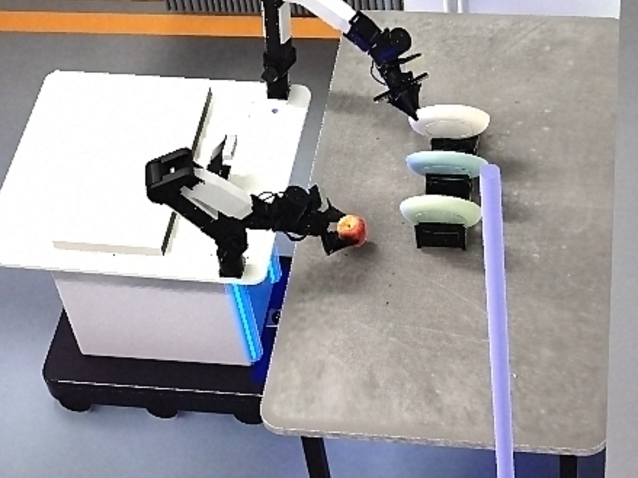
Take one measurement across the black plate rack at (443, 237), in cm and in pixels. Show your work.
Physical span ≈ 12.3 cm
Edge pixels: (415, 234), (467, 236)
Apparent span = √((467 − 415)² + (236 − 234)²) = 52 px
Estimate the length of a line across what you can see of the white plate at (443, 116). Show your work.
Physical span ≈ 19.3 cm
Edge pixels: (409, 122), (489, 122)
Apparent span = 489 − 409 = 80 px
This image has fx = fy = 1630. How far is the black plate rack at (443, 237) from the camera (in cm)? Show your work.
Depth = focal length × physical span / apparent span = 1630 × 12.3 / 52 = 385.6 cm
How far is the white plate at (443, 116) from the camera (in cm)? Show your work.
Depth = focal length × physical span / apparent span = 1630 × 19.3 / 80 = 393.2 cm
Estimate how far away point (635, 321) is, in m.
2.128
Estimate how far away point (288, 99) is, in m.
4.244
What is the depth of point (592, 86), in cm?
418.9
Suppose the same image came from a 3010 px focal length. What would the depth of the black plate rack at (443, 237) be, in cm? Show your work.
Depth = focal length × physical span / apparent span = 3010 × 12.3 / 52 = 712.0 cm
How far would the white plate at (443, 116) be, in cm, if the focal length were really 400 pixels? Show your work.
Depth = focal length × physical span / apparent span = 400 × 19.3 / 80 = 96.5 cm
